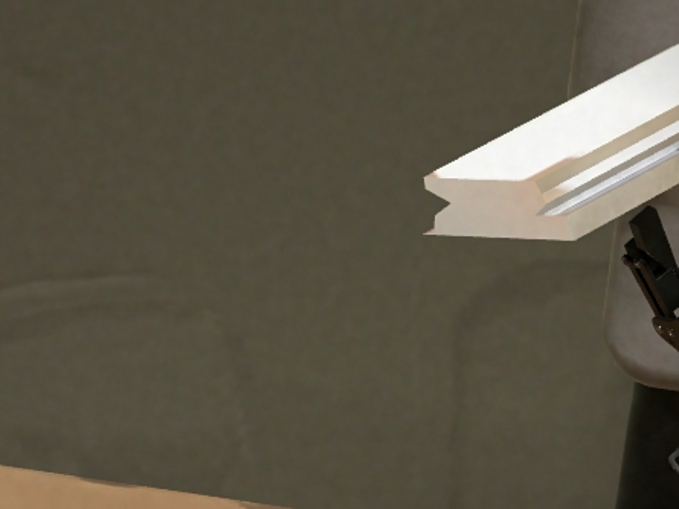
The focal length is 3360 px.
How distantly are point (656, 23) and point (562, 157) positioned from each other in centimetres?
22.6

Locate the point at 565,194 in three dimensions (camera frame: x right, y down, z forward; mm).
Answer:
(115, -31, 1708)

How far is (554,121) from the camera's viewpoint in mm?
1733

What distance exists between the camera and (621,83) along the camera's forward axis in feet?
5.746

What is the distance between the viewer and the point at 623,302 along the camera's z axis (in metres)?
2.052

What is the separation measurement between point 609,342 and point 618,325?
0.018m

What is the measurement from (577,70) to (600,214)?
259 millimetres

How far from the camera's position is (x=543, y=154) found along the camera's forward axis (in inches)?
67.36

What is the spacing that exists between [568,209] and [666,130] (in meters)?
0.070

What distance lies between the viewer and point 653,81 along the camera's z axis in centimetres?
174.9

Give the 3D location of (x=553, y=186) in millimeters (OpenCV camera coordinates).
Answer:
(108, -34, 1705)

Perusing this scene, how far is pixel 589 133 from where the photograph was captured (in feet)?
5.644

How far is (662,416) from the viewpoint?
2.119 m

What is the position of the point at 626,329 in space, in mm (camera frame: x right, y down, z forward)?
(176, 46, 2058)

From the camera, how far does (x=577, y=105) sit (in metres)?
1.740

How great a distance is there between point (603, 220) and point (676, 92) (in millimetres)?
80

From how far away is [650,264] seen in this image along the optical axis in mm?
1791

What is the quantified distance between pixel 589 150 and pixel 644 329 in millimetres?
359
